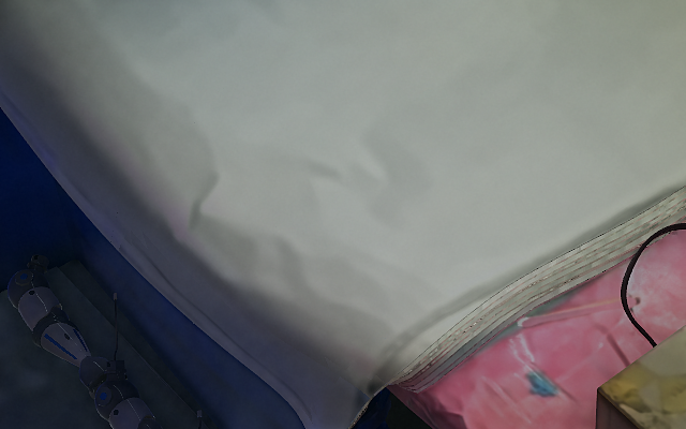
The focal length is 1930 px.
Point 455,215 lies at roughly 116.0 cm from the camera.
By my estimate, the white sheet near 552,283 is 113.8 cm from the camera.
The camera is separated from point 110,99 by 125.5 cm.
Along the camera's viewing axis, point 522,418 is 108.6 cm out.
From where the picture was taken, point 679,317 is about 112.2 cm away.
Point 289,86 lies at roughly 123.7 cm from the camera.
The distance from the camera to point 630,80 is 121.8 cm.
